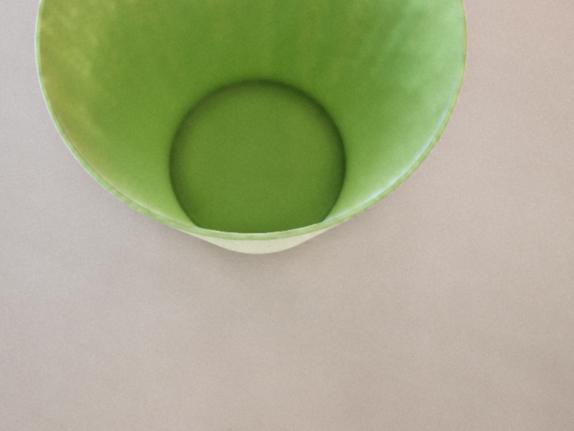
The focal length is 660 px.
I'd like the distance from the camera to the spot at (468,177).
Roughly 19.8 cm.
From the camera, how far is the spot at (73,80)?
Roughly 12.6 cm.
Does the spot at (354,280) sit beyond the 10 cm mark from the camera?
Yes.
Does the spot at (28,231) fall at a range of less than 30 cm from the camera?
Yes.
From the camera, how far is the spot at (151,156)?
Roughly 17.4 cm.
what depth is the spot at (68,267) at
Roughly 18.8 cm.
